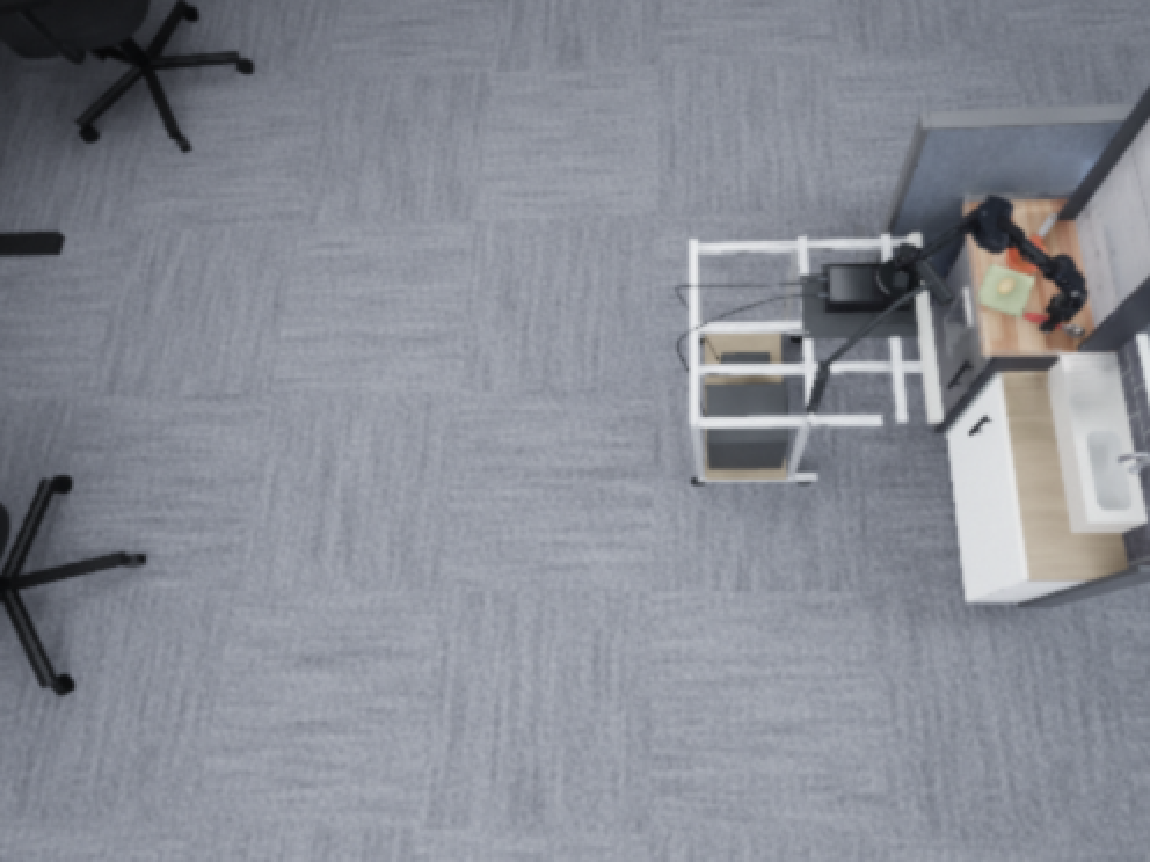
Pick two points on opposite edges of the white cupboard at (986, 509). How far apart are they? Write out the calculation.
Physical size ≈ 46.2 cm
Edge pixels: (973, 403), (997, 590)
Apparent size = √((997 − 973)² + (590 − 403)²) = 189 px
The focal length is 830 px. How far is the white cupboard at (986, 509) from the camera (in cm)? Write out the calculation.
Depth = focal length × physical size ÷ apparent size = 830 × 46.2 ÷ 189 = 202.9 cm
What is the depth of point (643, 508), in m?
2.378
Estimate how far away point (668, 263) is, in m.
2.637
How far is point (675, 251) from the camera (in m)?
2.649
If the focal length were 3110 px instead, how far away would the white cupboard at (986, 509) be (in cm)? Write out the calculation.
Depth = focal length × physical size ÷ apparent size = 3110 × 46.2 ÷ 189 = 760.2 cm
